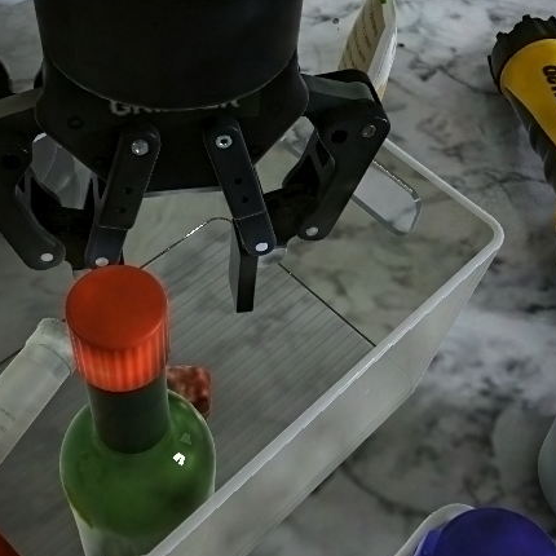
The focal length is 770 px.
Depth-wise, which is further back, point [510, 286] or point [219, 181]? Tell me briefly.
Farther: point [510, 286]

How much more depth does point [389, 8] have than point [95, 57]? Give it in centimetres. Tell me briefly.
Estimated 19.7cm.

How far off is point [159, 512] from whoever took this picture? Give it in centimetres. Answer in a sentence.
The depth is 23.7cm.

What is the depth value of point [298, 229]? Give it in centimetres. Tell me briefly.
Roughly 28.4cm.

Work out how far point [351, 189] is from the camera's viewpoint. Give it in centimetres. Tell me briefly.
Somewhere near 27.3cm.

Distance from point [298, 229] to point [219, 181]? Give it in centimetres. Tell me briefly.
Approximately 4.3cm.

